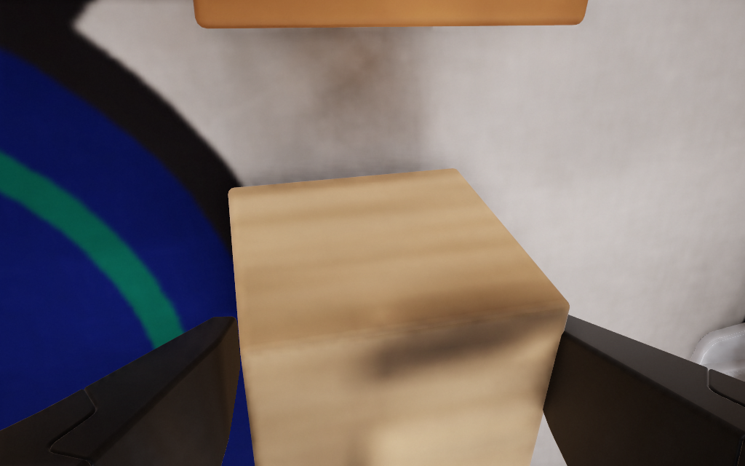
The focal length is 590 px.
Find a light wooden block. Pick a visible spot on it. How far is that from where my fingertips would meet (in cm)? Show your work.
Where the fingertips would meet: pixel (373, 341), depth ≈ 10.9 cm
Light wooden block: pixel (364, 264), depth ≈ 9.7 cm
Forward = object depth − fingertip depth = 9.7 − 10.9 = -1.2 cm
Right of the fingertips ≈ -0.2 cm
Down from the fingertips ≈ -1.5 cm
Straight-line distance = √(forward² + right² + down²) = √((-1.2)² + (-0.2)² + (-1.5)²) = 1.9 cm
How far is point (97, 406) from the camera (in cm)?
6.6
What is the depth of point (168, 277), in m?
0.14
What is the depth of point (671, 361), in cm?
7.9
